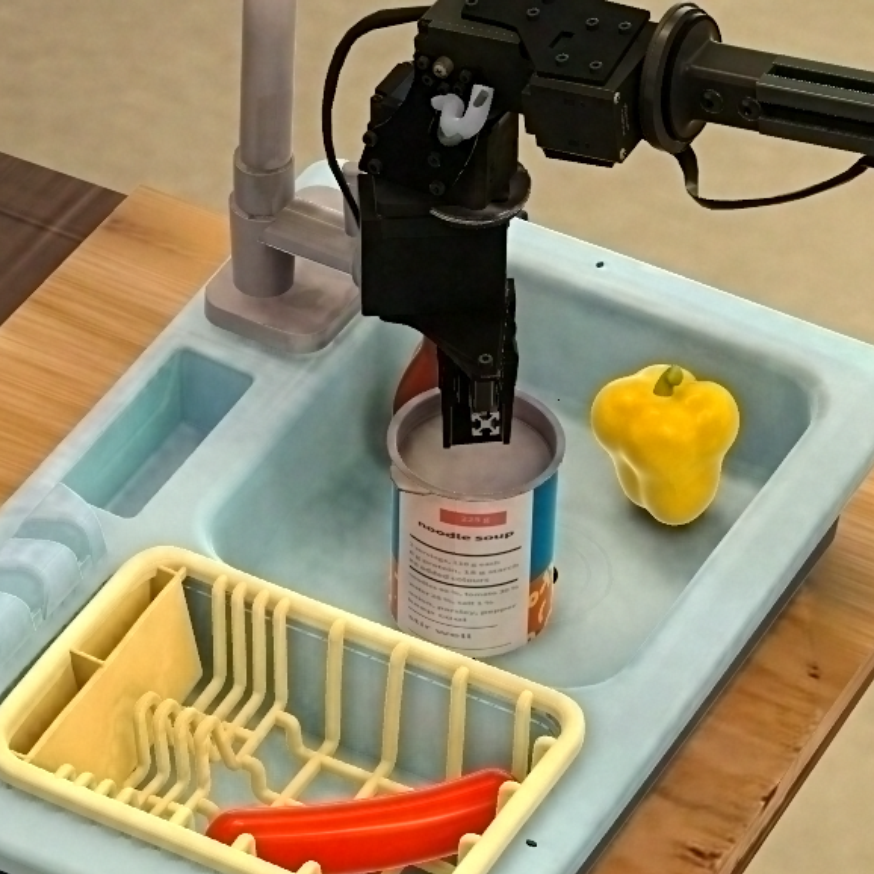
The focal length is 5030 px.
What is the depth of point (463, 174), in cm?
171.8
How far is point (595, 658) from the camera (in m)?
1.888
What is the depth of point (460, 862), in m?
1.738
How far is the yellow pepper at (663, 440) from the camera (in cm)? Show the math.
Actual span: about 5.5 cm
Edge pixels: (591, 409), (721, 466)
Span in the image = sqrt((721 - 591)^2 + (466 - 409)^2) = 142 px
Depth = focal length * actual span / span in the image = 5030 * 5.5 / 142 = 194.8 cm
